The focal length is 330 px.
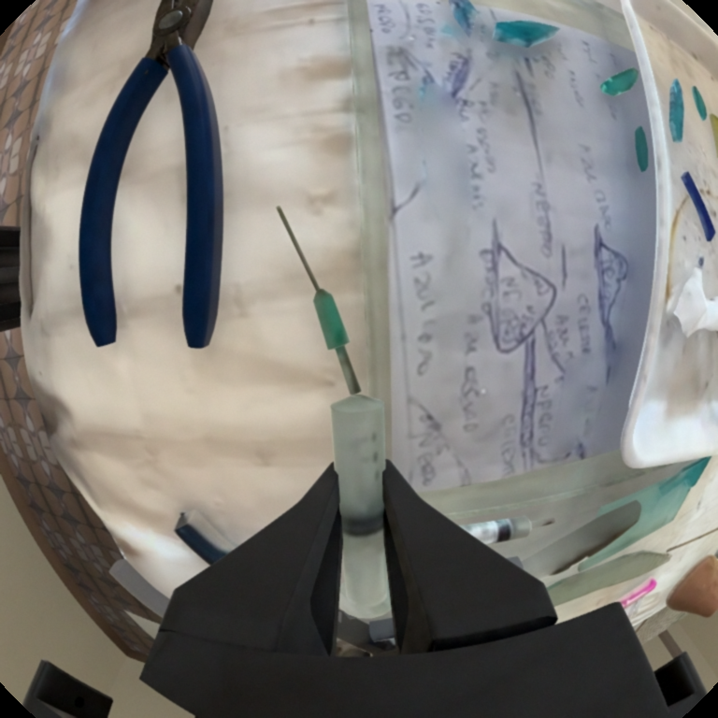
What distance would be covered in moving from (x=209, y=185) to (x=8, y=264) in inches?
11.80

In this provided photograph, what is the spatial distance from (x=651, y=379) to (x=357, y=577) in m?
0.152

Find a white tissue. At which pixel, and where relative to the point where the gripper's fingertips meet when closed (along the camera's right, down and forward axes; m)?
(691,318), offset (0.154, -0.059, -0.012)

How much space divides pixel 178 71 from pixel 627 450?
230mm

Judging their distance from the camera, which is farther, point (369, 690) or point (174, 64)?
point (174, 64)

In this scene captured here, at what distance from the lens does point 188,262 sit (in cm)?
9.4

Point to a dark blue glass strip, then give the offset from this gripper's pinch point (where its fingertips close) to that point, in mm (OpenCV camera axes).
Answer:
(690,183), offset (159, -125, -25)

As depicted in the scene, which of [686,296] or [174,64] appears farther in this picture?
[686,296]

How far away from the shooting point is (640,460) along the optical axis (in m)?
0.106

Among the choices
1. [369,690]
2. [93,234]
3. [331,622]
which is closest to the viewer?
[369,690]

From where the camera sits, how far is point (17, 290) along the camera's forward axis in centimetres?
19.5

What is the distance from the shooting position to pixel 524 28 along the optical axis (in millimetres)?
76

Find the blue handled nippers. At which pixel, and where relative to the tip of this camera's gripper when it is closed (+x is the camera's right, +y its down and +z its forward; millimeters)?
(203, 174), offset (-51, -99, -24)

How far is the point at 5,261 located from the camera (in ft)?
0.572

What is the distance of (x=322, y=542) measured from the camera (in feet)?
0.213

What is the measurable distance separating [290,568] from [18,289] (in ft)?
1.205

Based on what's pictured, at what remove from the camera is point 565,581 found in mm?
151

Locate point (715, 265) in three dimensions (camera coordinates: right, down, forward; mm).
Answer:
(190, -49, 98)

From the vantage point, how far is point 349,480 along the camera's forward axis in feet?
0.303

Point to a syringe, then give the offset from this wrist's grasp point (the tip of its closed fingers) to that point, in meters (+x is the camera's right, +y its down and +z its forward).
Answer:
(351,433), offset (-0.003, -0.020, -0.021)

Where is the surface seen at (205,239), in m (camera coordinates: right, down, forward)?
(-0.049, -0.038, 0.093)
